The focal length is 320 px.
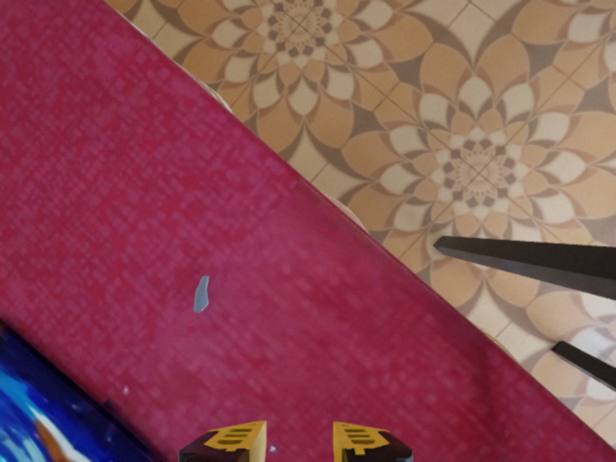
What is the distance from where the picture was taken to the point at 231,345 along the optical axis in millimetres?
244

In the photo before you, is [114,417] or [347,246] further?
[114,417]

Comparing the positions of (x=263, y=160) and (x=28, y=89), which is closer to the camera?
(x=263, y=160)

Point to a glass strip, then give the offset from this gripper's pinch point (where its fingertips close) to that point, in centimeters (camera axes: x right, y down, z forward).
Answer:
[204, 301], offset (-7.3, -6.2, 6.1)

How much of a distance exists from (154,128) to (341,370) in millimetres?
233

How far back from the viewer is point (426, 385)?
227 millimetres

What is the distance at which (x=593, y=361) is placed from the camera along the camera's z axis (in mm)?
816

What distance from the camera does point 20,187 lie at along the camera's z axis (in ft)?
0.869

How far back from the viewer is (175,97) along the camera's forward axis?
24.8cm

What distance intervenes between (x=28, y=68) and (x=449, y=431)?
431 millimetres

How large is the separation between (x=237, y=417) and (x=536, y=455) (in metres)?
0.212

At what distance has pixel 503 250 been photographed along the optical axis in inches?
22.24

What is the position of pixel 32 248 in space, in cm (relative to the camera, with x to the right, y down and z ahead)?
(-22.7, 1.5, 26.4)

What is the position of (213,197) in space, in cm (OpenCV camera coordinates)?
(-7.3, -2.5, 24.5)

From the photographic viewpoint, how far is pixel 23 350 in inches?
10.11

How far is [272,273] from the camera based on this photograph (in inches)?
9.44

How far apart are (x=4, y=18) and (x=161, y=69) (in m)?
0.148
